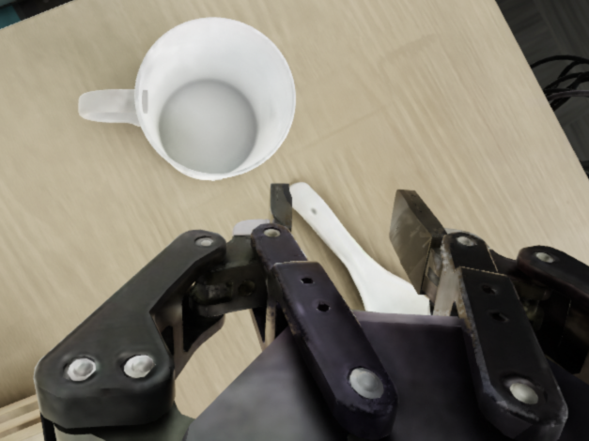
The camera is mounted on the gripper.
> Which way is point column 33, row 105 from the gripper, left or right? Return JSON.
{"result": "left"}
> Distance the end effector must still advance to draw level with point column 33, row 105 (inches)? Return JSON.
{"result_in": 4.0}
